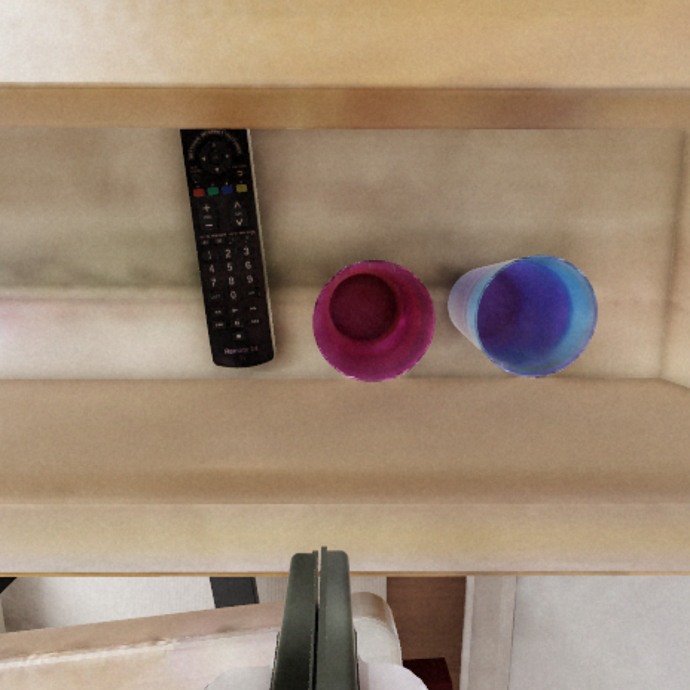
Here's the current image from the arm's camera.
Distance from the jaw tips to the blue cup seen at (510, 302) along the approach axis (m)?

0.208 metres forward.

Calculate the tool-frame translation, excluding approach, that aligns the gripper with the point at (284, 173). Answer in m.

To line the gripper up with the point at (284, 173) in its own frame, it should move 0.034 metres left and 0.177 metres up.

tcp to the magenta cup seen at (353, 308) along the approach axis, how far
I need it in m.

0.208 metres along the approach axis.

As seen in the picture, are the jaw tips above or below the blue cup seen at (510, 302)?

In the picture, the jaw tips are below the blue cup seen at (510, 302).

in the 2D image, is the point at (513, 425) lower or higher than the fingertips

In the 2D image, the point at (513, 425) appears higher than the fingertips.

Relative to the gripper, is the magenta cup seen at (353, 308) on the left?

no

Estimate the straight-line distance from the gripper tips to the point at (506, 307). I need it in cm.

It's 26.6 centimetres.

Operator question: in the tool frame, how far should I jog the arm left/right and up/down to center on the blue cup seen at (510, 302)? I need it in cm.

To center the blue cup seen at (510, 302) on the tool axis, the gripper moves 15.3 centimetres right and 7.3 centimetres up.

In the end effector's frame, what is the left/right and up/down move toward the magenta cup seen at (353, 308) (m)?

The gripper should go 0.022 metres right and 0.068 metres up.

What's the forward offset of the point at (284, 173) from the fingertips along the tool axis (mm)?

Approximately 200 millimetres.

